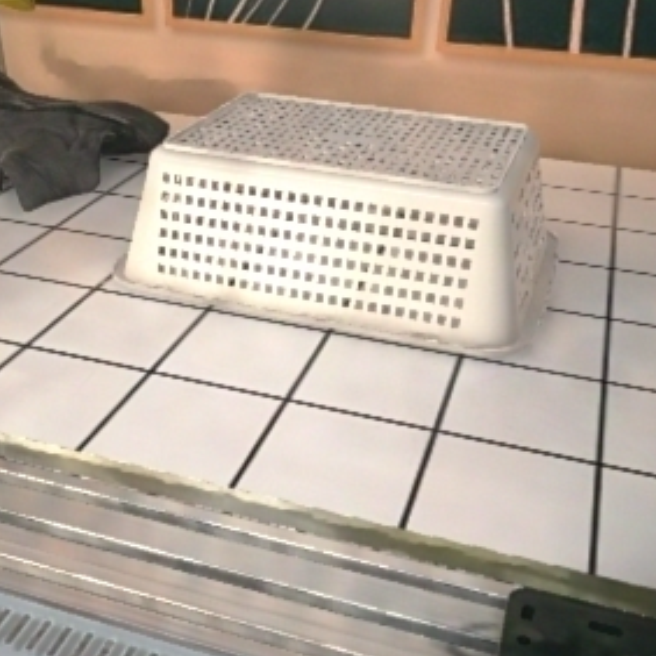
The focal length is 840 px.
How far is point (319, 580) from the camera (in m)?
0.423
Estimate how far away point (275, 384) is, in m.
0.570
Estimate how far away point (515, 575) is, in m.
0.447
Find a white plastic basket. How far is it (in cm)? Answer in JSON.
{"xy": [496, 271], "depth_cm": 59.1}
